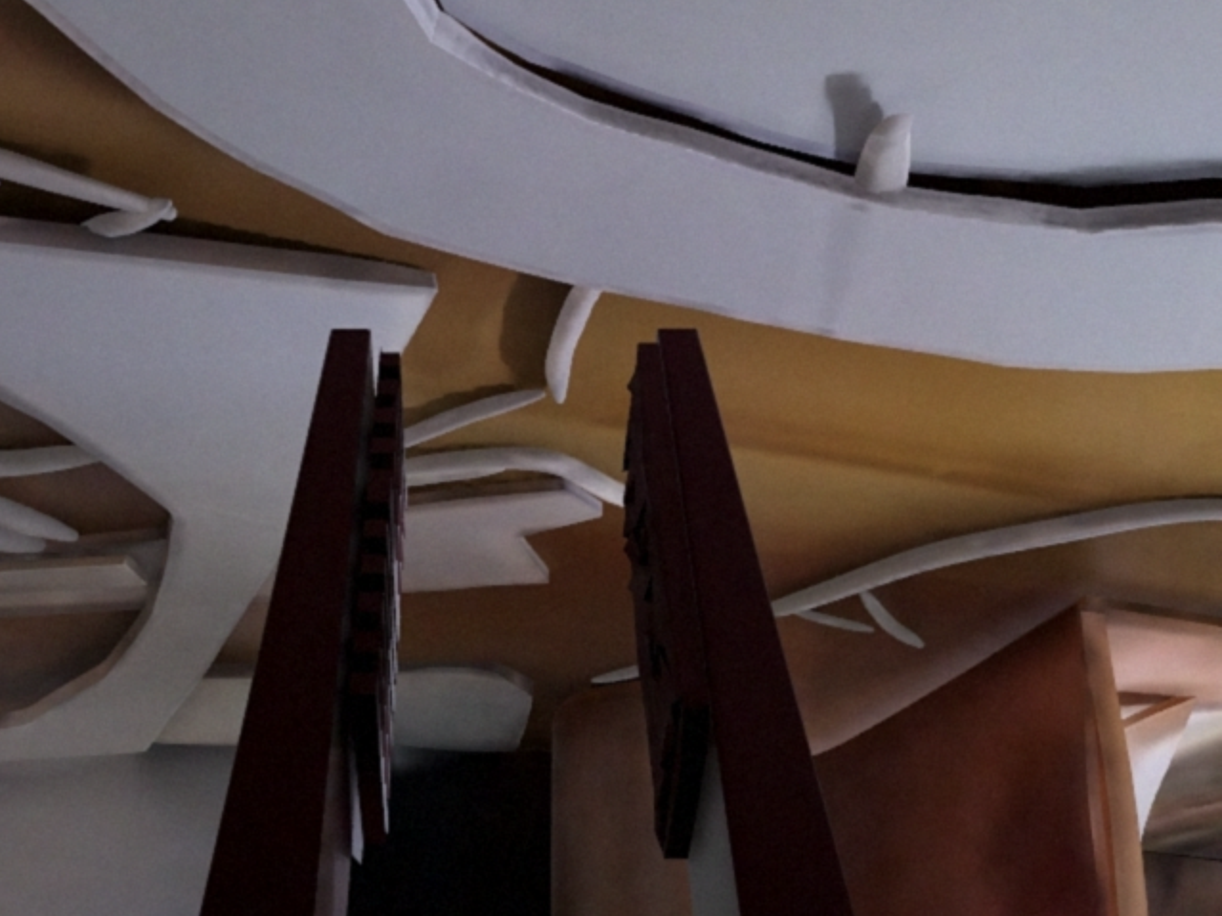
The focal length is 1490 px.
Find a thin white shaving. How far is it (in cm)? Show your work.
Position in the image: (547, 459)
Edges: (427, 455), (621, 482)
Apparent size = √((621 - 427)² + (482 - 455)²) = 196 px
Actual size ≈ 3.9 cm
Distance = focal length × actual size / apparent size = 1490 × 3.9 / 196 = 29.6 cm
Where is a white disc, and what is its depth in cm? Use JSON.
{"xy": [331, 75], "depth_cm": 17.9}
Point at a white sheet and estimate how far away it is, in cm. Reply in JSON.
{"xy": [50, 301], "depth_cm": 22.4}
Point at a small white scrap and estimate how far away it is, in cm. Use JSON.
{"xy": [886, 178], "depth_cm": 19.6}
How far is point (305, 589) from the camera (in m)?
0.120
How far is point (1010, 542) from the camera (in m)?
0.308
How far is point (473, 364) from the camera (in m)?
0.259
